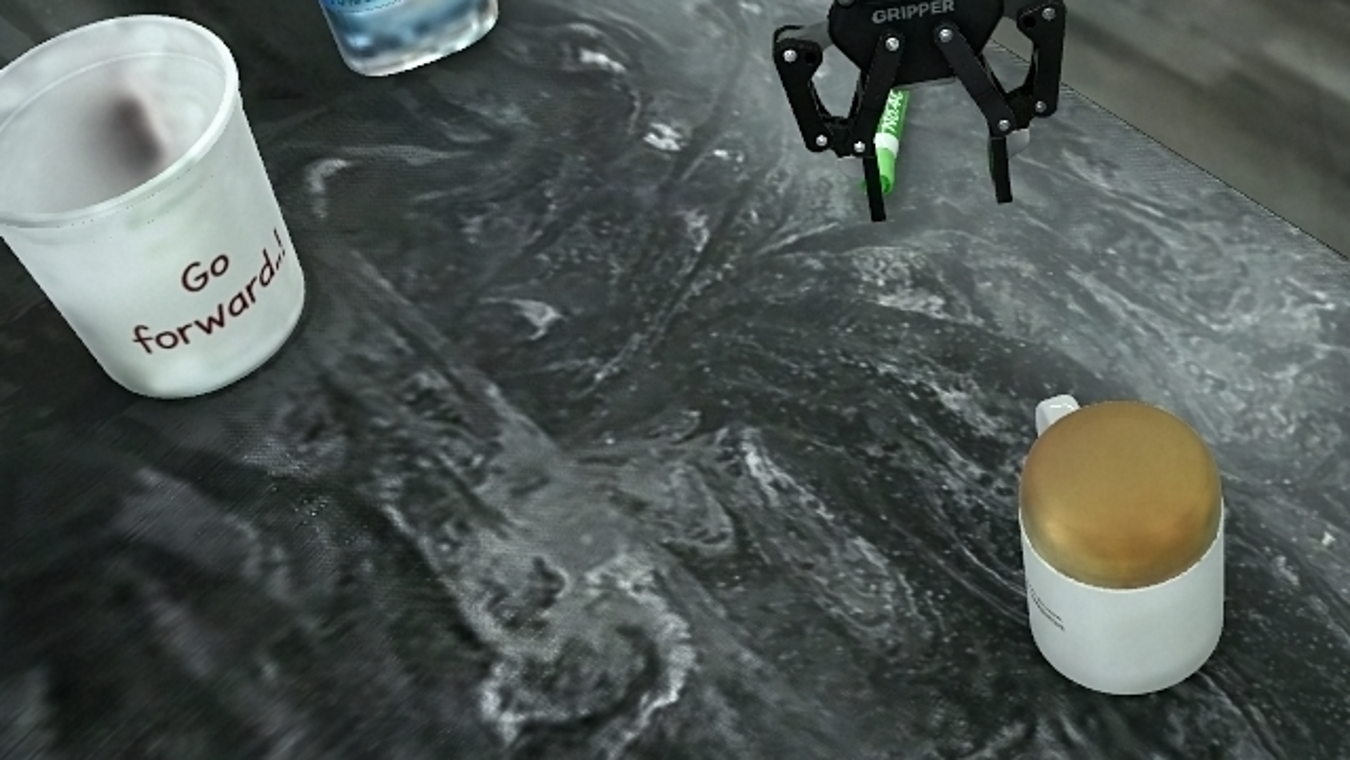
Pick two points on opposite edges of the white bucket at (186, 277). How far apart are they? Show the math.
Actual size ≈ 21.3 cm
Opposite edges: (79, 27), (196, 394)
Size in the image = sqrt((196 - 79)^2 + (394 - 27)^2) = 385 px
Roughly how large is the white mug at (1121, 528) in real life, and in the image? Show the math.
Actual size ≈ 13.5 cm
Opposite edges: (1121, 401), (1121, 694)
Size in the image = 694 - 401 = 293 px
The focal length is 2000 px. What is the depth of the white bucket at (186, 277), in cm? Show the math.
Distance = focal length * actual size / size in the image = 2000 * 21.3 / 385 = 110.6 cm
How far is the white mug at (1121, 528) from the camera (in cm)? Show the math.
Distance = focal length * actual size / size in the image = 2000 * 13.5 / 293 = 92.2 cm
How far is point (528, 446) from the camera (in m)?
1.060
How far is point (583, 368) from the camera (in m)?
1.089
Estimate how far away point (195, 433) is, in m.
1.113
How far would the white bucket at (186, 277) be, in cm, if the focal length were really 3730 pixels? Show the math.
Distance = focal length * actual size / size in the image = 3730 * 21.3 / 385 = 206.4 cm
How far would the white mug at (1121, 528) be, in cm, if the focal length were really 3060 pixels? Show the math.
Distance = focal length * actual size / size in the image = 3060 * 13.5 / 293 = 141.0 cm
